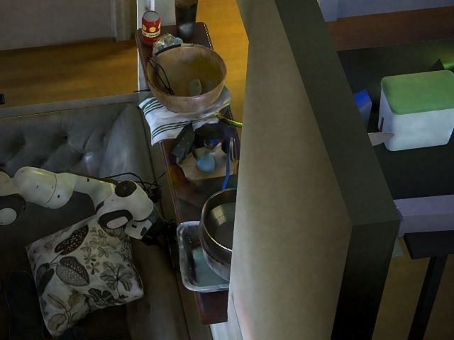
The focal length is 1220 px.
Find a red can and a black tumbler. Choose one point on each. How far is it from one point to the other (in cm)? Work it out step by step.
Red can: pixel (147, 32), depth ≈ 431.4 cm
Black tumbler: pixel (187, 8), depth ≈ 428.5 cm
Gap across the image ≈ 16.1 cm
Depth gap = 431.4 - 428.5 = 2.9 cm
Straight-line distance = √(gap across the image² + depth gap²) = √(16.1² + 2.9²) = 16.4 cm
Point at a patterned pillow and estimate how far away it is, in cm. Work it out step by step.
Location: (78, 252)
Opposite edges: (37, 293), (131, 251)
Span in the image = √((131 - 37)² + (293 - 251)²) = 103 px
Real span ≈ 35.3 cm
Depth = focal length × real span / span in the image = 1220 × 35.3 / 103 = 418.1 cm
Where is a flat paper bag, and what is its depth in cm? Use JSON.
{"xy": [187, 163], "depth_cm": 399.8}
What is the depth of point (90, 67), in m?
5.839
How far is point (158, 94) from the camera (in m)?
4.041
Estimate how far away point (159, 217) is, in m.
4.056
